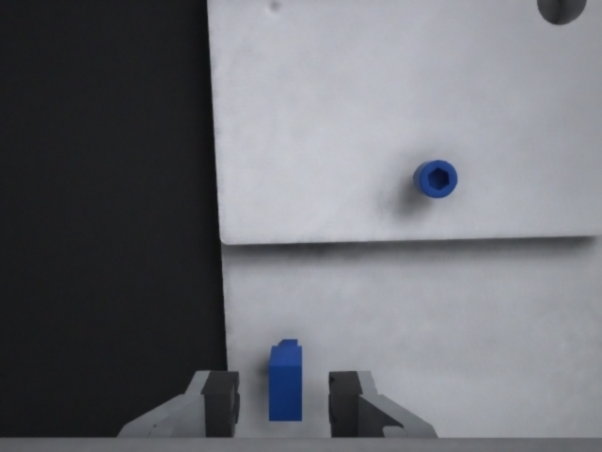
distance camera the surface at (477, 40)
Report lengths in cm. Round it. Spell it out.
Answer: Thirteen centimetres
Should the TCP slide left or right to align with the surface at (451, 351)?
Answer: Right
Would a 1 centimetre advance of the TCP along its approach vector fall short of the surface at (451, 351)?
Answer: Yep
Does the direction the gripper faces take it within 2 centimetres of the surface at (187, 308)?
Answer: Nope
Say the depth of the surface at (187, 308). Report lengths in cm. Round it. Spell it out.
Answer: Seventeen centimetres
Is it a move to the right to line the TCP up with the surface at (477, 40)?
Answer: Yep
